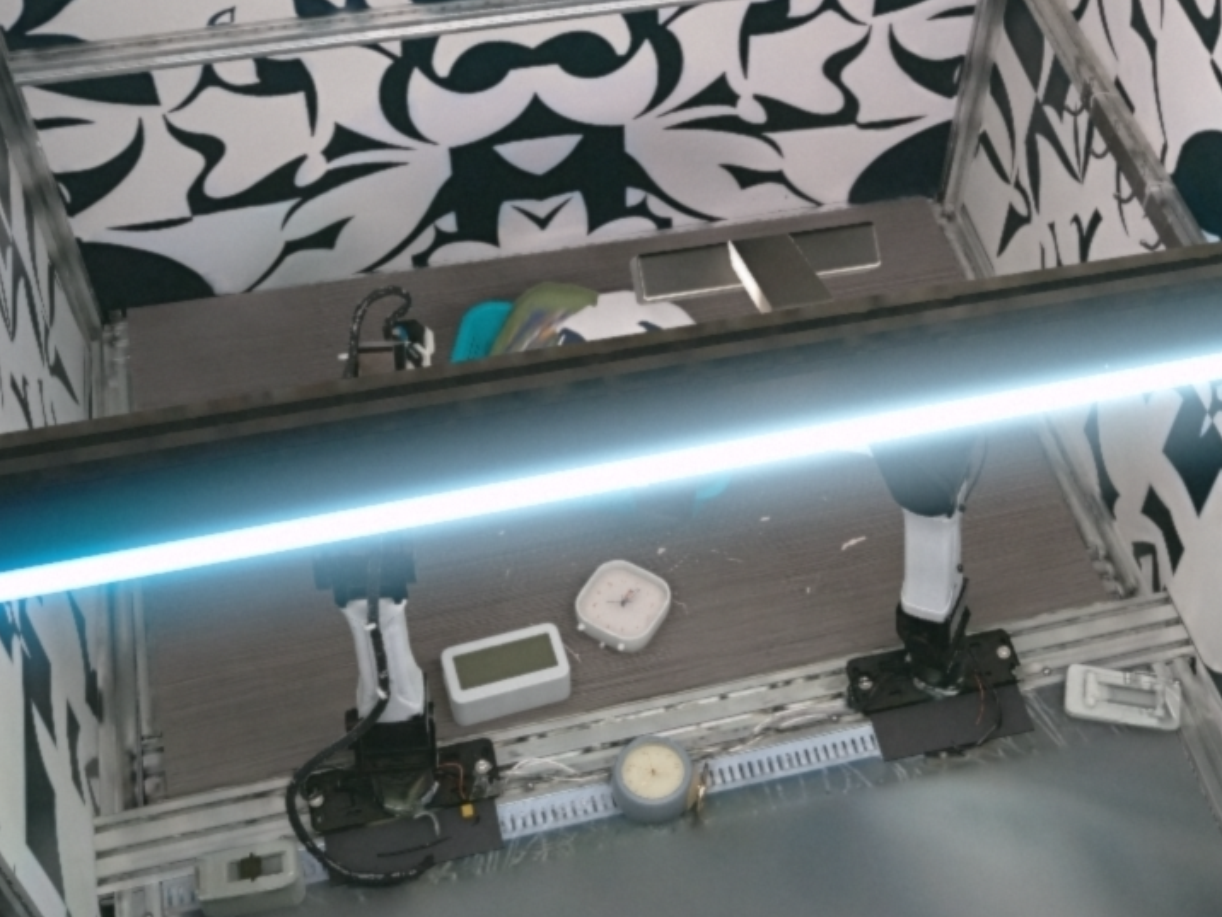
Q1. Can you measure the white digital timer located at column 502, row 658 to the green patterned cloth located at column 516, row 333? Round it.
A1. Approximately 0.4 metres.

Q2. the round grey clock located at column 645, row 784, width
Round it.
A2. 0.1 metres or so.

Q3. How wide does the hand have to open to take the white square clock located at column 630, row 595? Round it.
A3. About 0.1 metres.

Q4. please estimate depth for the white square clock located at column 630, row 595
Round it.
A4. Estimated at 2.0 metres.

